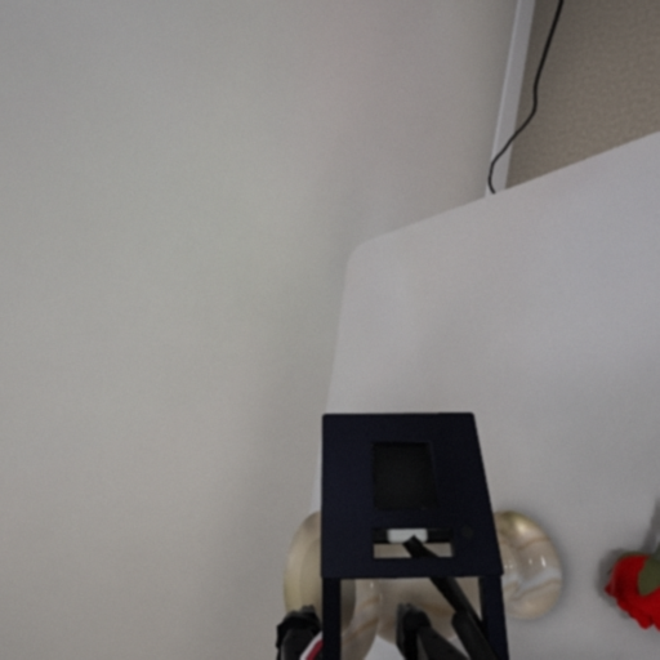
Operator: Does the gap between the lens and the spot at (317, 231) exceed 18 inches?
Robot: yep
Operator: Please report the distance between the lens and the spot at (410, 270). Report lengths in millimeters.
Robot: I'd say 518 millimeters.
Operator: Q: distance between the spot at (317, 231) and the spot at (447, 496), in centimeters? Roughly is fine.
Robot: About 88 centimeters, straight-line.
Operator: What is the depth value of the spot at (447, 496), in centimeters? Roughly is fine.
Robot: Its depth is about 11 centimeters.
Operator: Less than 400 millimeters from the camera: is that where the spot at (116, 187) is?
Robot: nope
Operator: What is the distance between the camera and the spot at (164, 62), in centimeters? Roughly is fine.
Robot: Looks like 74 centimeters.
